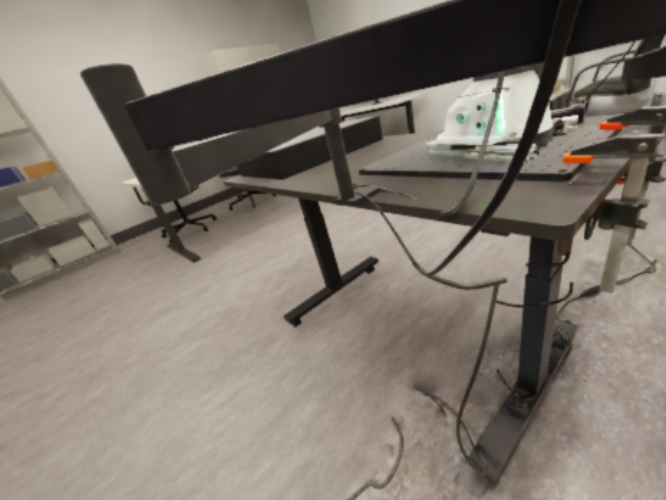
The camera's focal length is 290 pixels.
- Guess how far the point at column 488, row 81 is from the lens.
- It's about 20.8 in away.
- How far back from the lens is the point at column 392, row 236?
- Approximately 81.1 in.
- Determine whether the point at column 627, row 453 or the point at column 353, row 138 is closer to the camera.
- That's the point at column 627, row 453.
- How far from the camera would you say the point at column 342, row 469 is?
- Maybe 32.6 in.
